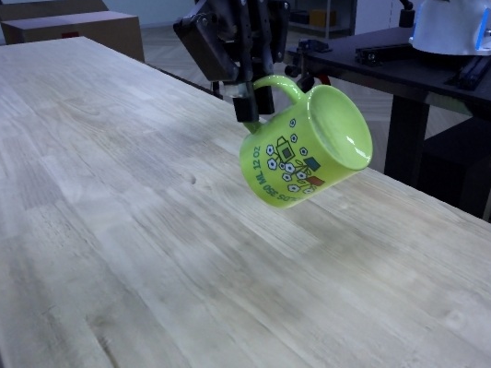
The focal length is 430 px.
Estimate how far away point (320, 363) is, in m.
0.36
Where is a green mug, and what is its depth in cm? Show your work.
Position in the image: (283, 176)
Opposite edges: (239, 161), (353, 102)
Size in pixels = √((353 − 239)² + (161 − 102)²) = 128 px
Physical size ≈ 12.1 cm
Depth = focal length × physical size / size in pixels = 430 × 12.1 / 128 = 40.6 cm
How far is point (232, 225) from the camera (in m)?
0.53
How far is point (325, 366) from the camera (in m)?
0.36
